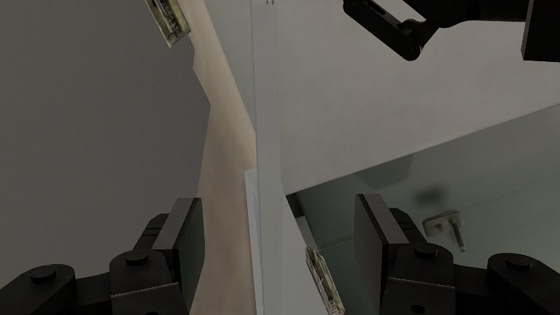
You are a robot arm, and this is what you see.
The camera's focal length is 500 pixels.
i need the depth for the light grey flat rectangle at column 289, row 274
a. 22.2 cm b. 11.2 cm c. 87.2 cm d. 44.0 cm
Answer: d. 44.0 cm
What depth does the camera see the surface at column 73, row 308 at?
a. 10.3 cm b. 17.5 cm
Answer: a. 10.3 cm
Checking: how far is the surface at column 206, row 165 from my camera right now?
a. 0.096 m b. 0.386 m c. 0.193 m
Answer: b. 0.386 m
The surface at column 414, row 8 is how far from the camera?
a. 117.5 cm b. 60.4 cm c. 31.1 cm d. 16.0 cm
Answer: c. 31.1 cm
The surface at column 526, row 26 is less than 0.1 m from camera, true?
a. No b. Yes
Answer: a. No
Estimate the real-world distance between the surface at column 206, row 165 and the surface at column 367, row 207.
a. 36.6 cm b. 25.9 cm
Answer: b. 25.9 cm
